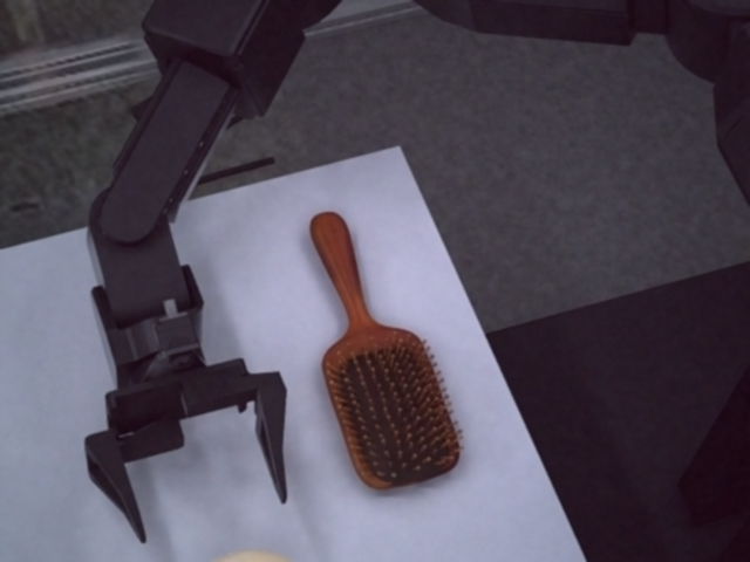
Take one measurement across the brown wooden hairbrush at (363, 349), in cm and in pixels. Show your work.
Physical size ≈ 7.8 cm
Opposite edges: (321, 365), (413, 332)
Size in pixels = √((413 − 321)² + (365 − 332)²) = 98 px
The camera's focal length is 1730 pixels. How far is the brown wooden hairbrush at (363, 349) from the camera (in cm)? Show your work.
Depth = focal length × physical size ÷ size in pixels = 1730 × 7.8 ÷ 98 = 137.7 cm
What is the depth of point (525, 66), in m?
2.419
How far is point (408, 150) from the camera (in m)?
2.330
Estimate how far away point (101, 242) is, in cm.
126.4
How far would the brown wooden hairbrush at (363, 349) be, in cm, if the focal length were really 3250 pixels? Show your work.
Depth = focal length × physical size ÷ size in pixels = 3250 × 7.8 ÷ 98 = 258.7 cm
